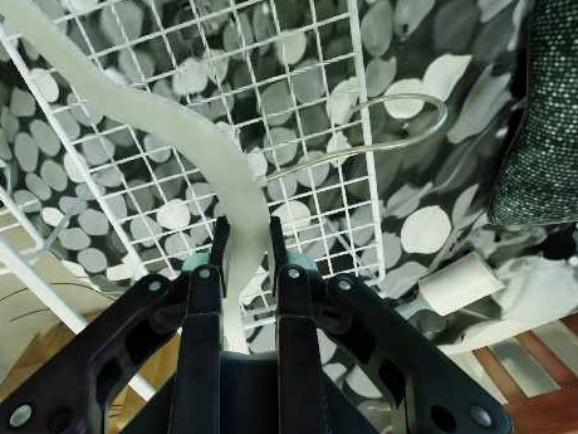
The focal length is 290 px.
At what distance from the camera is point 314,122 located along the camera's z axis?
1.327 feet

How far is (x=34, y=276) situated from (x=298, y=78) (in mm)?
339

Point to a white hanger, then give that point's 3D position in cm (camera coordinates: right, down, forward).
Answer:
(137, 112), at (-6.3, -4.4, 10.8)

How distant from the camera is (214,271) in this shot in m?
0.115

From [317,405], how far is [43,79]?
433 millimetres

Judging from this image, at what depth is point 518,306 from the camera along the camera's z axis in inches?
21.18

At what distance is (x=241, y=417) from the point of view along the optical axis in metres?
0.080

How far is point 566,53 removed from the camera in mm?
336

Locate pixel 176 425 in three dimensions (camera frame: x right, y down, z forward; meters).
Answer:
(-0.027, 0.048, 0.071)

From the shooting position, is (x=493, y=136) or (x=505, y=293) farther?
(x=505, y=293)

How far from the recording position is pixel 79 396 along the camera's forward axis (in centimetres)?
7.6

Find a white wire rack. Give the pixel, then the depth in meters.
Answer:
(354,16), 0.204 meters

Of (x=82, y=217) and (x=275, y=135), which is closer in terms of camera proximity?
(x=275, y=135)

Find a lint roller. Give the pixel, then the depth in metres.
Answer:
(456, 277), 0.514 metres

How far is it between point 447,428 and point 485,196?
0.481 metres

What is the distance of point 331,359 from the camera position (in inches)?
26.45

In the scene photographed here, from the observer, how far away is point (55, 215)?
402 millimetres

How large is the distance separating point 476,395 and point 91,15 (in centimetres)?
41.6

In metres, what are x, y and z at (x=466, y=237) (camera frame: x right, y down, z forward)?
(0.288, 0.026, 0.544)

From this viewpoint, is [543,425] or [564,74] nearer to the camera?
[564,74]
